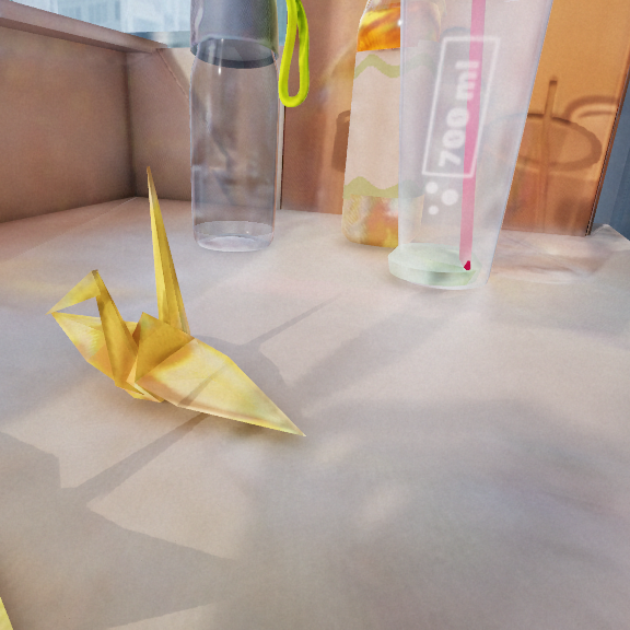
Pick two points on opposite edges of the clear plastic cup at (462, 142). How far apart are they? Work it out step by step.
True size ≈ 6.7 cm
Edges: (399, 139), (520, 145)
Apparent size = √((520 - 399)² + (145 - 139)²) = 121 px
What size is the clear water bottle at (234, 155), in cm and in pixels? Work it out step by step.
True size ≈ 14.1 cm
Edges: (234, 39), (234, 251)
Apparent size = 251 - 39 = 212 px
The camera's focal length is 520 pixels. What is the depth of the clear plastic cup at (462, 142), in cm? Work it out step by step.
Distance from the camera = focal length · true size / apparent size = 520 · 6.7 / 121 = 28.8 cm
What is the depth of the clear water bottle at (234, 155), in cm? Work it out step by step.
Distance from the camera = focal length · true size / apparent size = 520 · 14.1 / 212 = 34.6 cm
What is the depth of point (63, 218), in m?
0.50
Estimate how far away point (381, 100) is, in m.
0.38
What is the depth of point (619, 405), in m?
0.19
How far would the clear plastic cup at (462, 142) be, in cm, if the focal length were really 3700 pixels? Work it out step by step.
Distance from the camera = focal length · true size / apparent size = 3700 · 6.7 / 121 = 204.9 cm
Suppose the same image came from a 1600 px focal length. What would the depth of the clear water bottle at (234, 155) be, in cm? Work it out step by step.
Distance from the camera = focal length · true size / apparent size = 1600 · 14.1 / 212 = 106.4 cm
